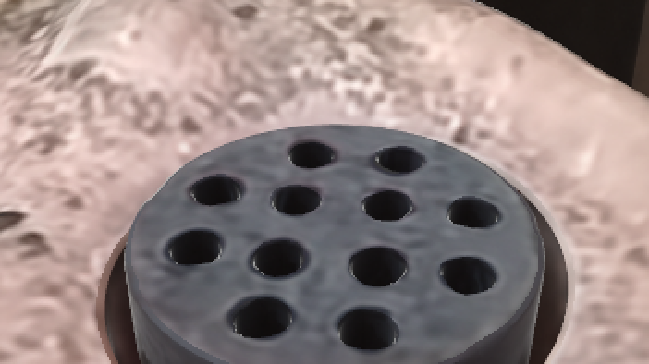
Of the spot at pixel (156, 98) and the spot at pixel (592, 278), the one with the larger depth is the spot at pixel (156, 98).
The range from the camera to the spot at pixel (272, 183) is 24.1 cm.
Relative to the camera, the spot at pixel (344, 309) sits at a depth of 20.2 cm.
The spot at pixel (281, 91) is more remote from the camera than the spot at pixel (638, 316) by 8.0 cm.
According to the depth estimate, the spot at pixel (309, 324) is 19.8 cm from the camera.
